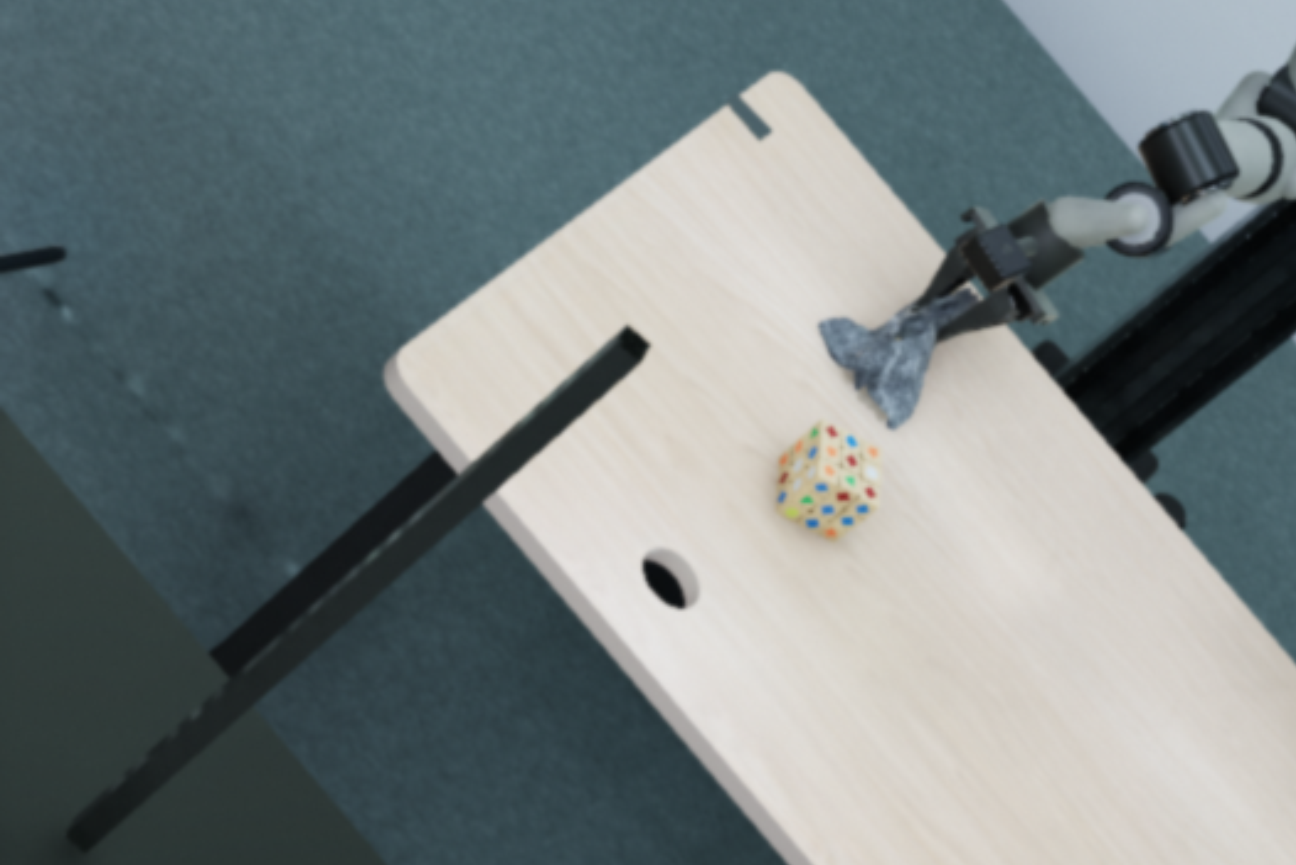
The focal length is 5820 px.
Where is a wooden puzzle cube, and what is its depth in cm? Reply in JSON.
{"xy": [819, 491], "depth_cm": 431.0}
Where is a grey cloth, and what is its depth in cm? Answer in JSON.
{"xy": [885, 368], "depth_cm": 446.0}
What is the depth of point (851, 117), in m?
5.822
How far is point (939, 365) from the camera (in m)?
4.552
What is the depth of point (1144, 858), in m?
4.372
